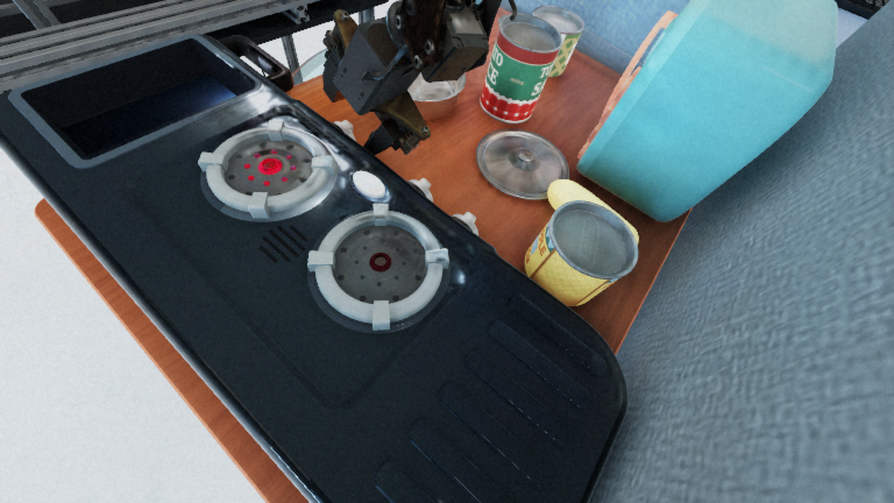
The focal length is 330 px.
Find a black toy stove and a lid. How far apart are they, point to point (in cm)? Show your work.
Black toy stove: at (435, 367), depth ≈ 18.6 cm
Lid: at (526, 161), depth ≈ 32.7 cm
Offset in the image plane ≈ 17.7 cm
Depth offset = 32.7 − 18.6 = 14.1 cm
Total distance = √(offset in the image plane² + depth offset²) = √(17.7² + 14.1²) = 22.6 cm
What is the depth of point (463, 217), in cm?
25.7
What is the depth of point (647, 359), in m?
0.230
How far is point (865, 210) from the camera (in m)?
0.151
